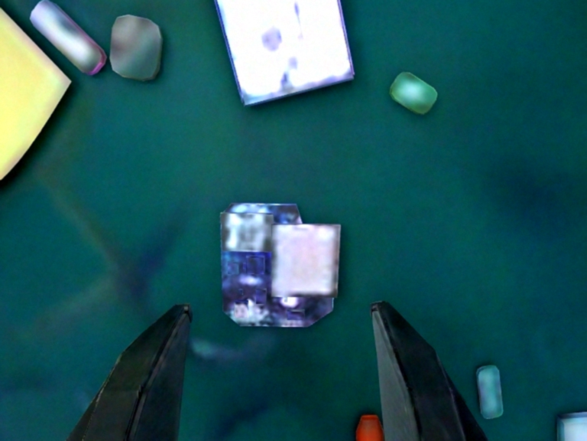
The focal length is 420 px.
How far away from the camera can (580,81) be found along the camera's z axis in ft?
0.331

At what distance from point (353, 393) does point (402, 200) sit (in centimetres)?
6.0

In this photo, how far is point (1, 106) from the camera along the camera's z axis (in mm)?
99

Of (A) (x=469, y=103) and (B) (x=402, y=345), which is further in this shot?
(A) (x=469, y=103)

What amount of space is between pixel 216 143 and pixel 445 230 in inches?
2.50

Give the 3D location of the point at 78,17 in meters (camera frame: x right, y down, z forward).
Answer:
(-0.050, -0.047, 0.098)

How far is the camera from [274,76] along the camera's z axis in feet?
0.316

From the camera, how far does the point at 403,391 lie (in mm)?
69

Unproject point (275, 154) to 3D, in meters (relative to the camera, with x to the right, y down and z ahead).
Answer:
(-0.005, -0.017, 0.106)

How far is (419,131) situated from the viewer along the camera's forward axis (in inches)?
4.11

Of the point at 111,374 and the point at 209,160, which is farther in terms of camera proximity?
the point at 209,160

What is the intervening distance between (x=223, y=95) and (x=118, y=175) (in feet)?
0.112

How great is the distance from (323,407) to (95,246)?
3.18 inches

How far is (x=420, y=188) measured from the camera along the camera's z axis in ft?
0.355

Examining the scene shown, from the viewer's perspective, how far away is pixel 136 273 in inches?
4.53

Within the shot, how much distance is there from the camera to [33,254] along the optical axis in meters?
0.114

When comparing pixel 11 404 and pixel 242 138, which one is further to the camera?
pixel 11 404

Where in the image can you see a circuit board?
(257, 253)
